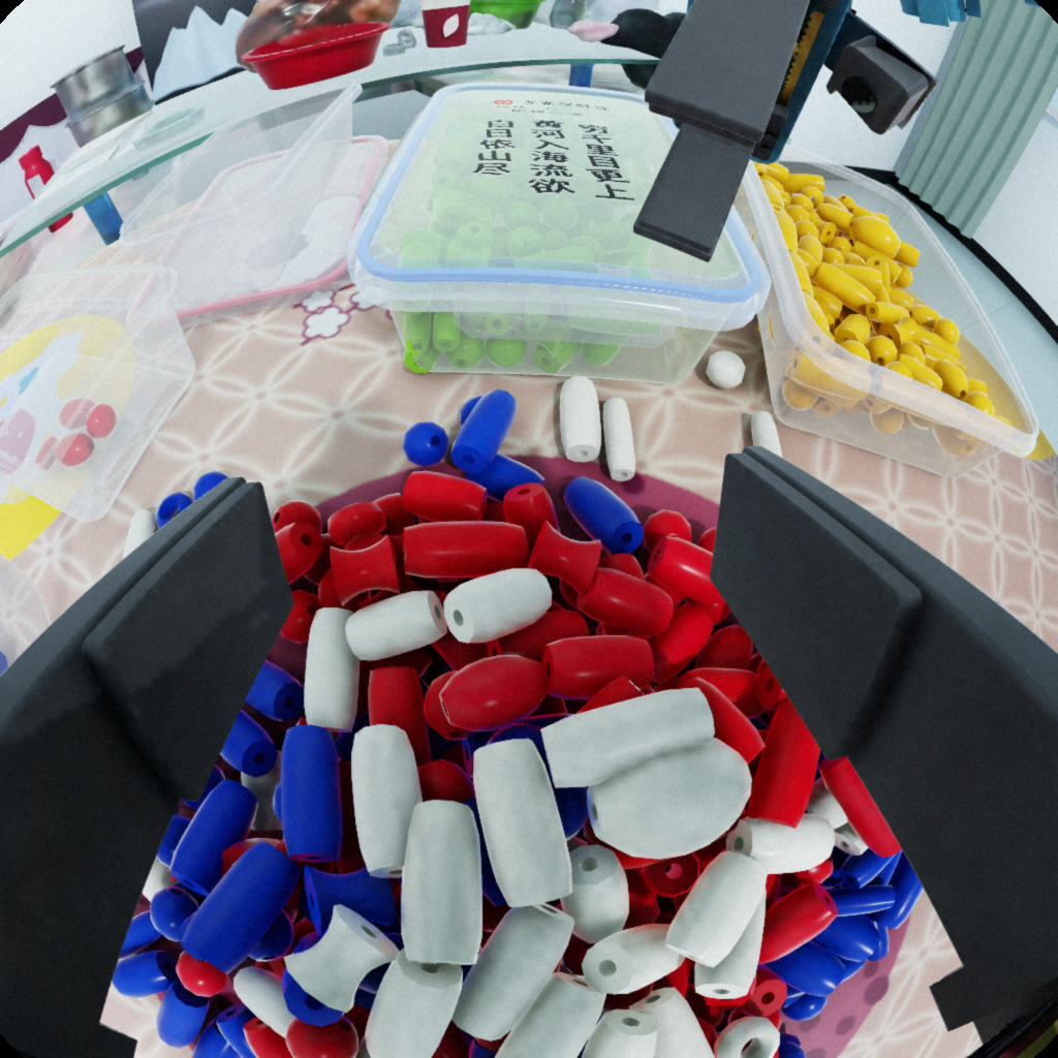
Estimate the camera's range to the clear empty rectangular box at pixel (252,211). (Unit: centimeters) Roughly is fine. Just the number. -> 16
